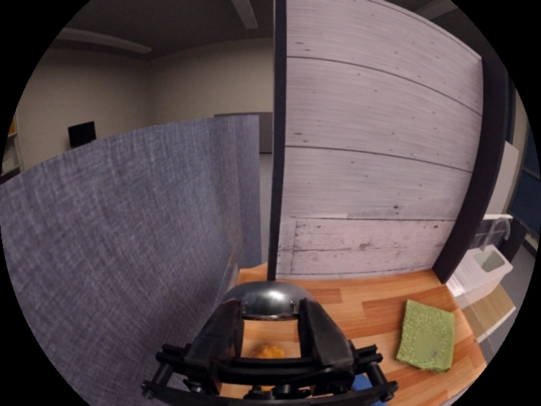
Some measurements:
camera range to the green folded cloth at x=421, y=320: 17.2 centimetres
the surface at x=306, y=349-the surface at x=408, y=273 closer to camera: the surface at x=306, y=349
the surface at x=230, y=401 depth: 3.4 centimetres
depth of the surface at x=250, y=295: 12.0 centimetres
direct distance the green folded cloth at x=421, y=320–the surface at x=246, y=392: 25.5 centimetres
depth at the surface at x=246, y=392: 12.7 centimetres
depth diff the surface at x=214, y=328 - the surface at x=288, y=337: -12.3 centimetres
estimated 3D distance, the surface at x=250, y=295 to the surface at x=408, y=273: 32.0 centimetres
